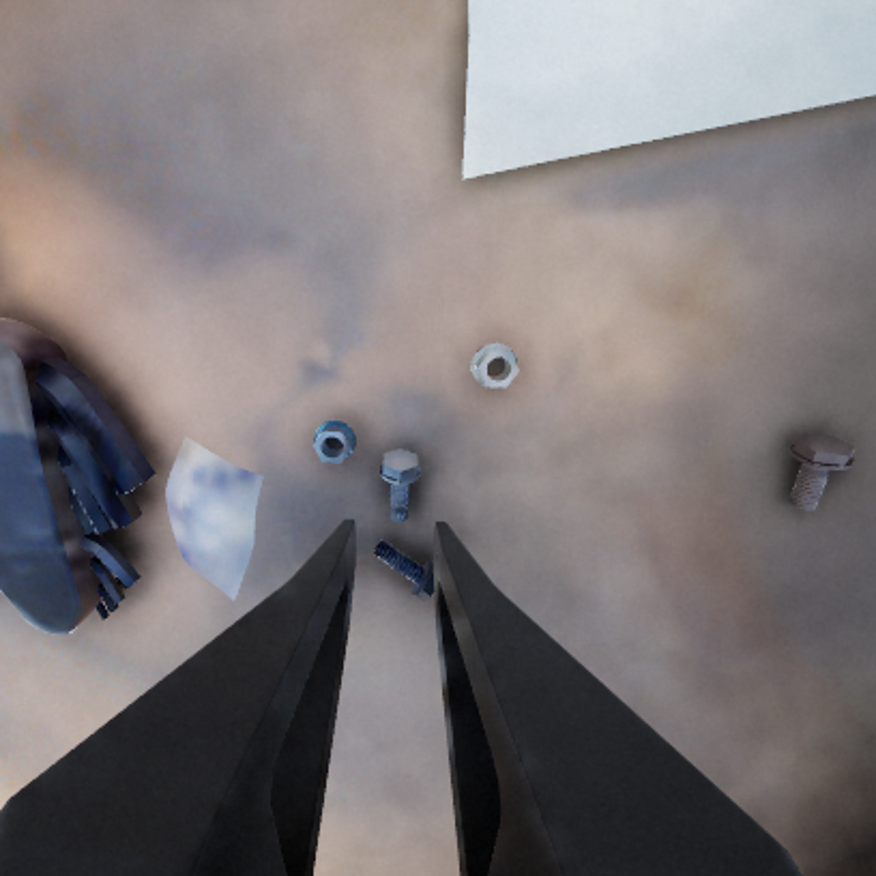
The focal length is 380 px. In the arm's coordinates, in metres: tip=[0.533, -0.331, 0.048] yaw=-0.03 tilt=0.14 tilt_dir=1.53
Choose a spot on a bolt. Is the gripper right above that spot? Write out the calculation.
Bolt: at (400, 475)
Spot straight below the gripper: (395, 514)
Error right in the image ≈ 0.001 m
Error up in the image ≈ 0.017 m
Image right, in the arm's axes = (cos(yaw), sin(yaw)) = (cos(-0.03), sin(-0.03)) = (1.000, -0.030)
Image up, in the arm's axes = (-sin(yaw), cos(yaw)) = (0.030, 1.000)
Move = error right × image right + error up × image up = 0.001 × (1.000, -0.030) + 0.017 × (0.030, 1.000) = (0.002, 0.017) m
Target = tip + move = (0.533, -0.331) + (0.002, 0.017) = (0.535, -0.314) m
Length of the move = √(0.002² + 0.017²) = 0.017 m
Lined up (within 0.02 m)? 0.017 < 0.02, so yes
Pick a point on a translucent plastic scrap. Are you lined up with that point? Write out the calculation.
Translucent plastic scrap: at (211, 482)
Spot straight below the gripper: (395, 514)
Error right in the image ≈ -0.056 m
Error up in the image ≈ 0.010 m
Image right, in the arm's axes = (cos(yaw), sin(yaw)) = (cos(-0.03), sin(-0.03)) = (1.000, -0.030)
Image up, in the arm's axes = (-sin(yaw), cos(yaw)) = (0.030, 1.000)
Move = error right × image right + error up × image up = -0.056 × (1.000, -0.030) + 0.010 × (0.030, 1.000) = (-0.056, 0.012) m
Target = tip + move = (0.533, -0.331) + (-0.056, 0.012) = (0.477, -0.319) m
Length of the move = √((-0.056)² + 0.012²) = 0.057 m
Lined up (within 0.02 m)? 0.057 ≥ 0.02, so no
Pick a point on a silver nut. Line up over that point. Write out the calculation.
Silver nut: at (492, 348)
Spot straight below the gripper: (395, 514)
Error right in the image ≈ 0.027 m
Error up in the image ≈ 0.052 m
Image right, in the arm's axes = (cos(yaw), sin(yaw)) = (cos(-0.03), sin(-0.03)) = (1.000, -0.030)
Image up, in the arm's axes = (-sin(yaw), cos(yaw)) = (0.030, 1.000)
Move = error right × image right + error up × image up = 0.027 × (1.000, -0.030) + 0.052 × (0.030, 1.000) = (0.029, 0.051) m
Target = tip + move = (0.533, -0.331) + (0.029, 0.051) = (0.562, -0.280) m
Length of the move = √(0.029² + 0.051²) = 0.059 m
Lined up already (within 0.02 m)? 0.059 ≥ 0.02, so no
